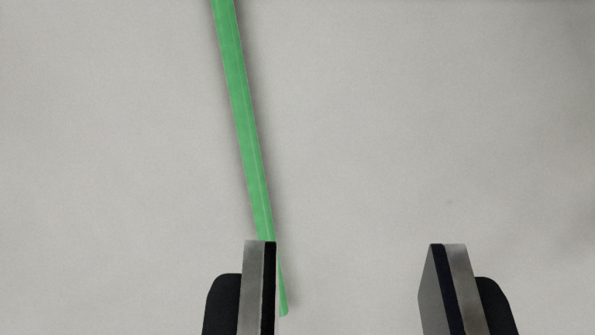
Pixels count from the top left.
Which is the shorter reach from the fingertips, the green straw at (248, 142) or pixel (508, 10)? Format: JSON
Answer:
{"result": "green straw at (248, 142)"}
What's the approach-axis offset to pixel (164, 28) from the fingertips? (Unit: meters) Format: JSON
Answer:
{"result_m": 0.110}
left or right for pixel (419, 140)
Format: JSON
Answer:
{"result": "right"}
